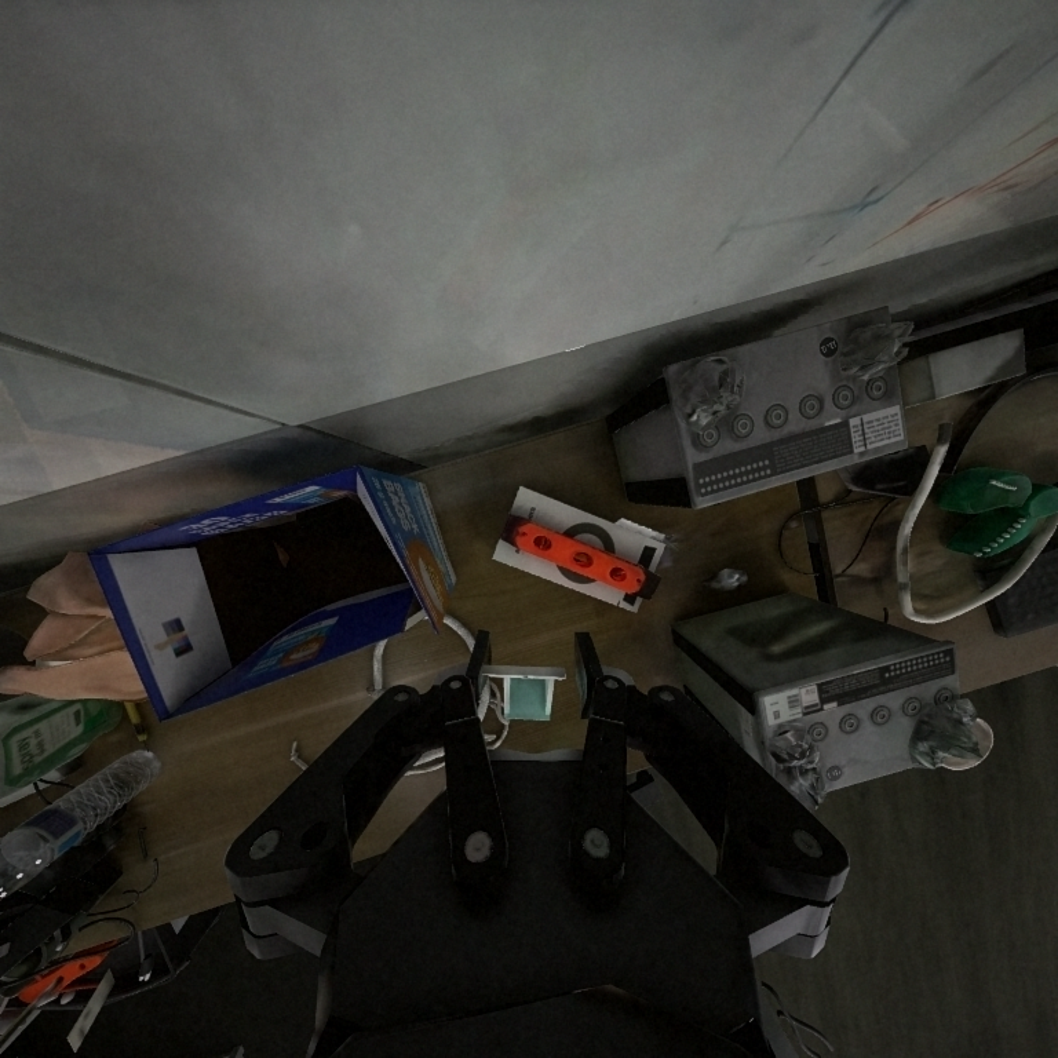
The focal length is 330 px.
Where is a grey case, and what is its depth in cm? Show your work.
Pixel: (765, 434)
Edges: (751, 343), (789, 481)
Size in the image = √((789 − 751)² + (481 − 343)²) = 143 px
Actual size ≈ 13.9 cm
Depth = focal length × actual size ÷ size in the image = 330 × 13.9 ÷ 143 = 32.1 cm
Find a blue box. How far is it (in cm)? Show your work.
Pixel: (170, 591)
Edges: (250, 497), (304, 670)
Size in the image = √((304 − 250)² + (670 − 497)²) = 181 px
Actual size ≈ 16.1 cm
Depth = focal length × actual size ÷ size in the image = 330 × 16.1 ÷ 181 = 29.4 cm
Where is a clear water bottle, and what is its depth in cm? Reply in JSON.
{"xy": [50, 843], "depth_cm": 39.9}
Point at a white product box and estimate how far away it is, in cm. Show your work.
Pixel: (579, 528)
Edges: (515, 495), (661, 554)
Size in the image = √((661 − 515)² + (554 − 495)²) = 157 px
Actual size ≈ 23.0 cm
Depth = focal length × actual size ÷ size in the image = 330 × 23.0 ÷ 157 = 48.3 cm
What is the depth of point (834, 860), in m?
0.070
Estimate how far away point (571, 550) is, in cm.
44.9
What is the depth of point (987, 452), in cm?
54.5
